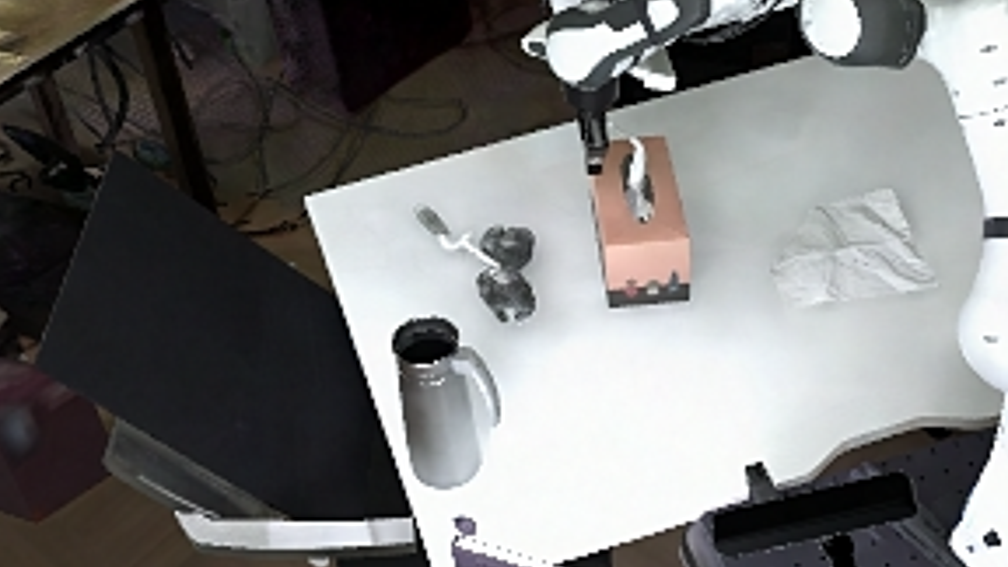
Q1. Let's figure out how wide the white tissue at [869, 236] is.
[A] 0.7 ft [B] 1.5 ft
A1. A

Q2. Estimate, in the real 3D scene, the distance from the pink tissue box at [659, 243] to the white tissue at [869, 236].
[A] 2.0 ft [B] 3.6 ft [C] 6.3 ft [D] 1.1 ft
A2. D

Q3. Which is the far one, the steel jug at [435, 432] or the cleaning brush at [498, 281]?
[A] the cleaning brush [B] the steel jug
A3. A

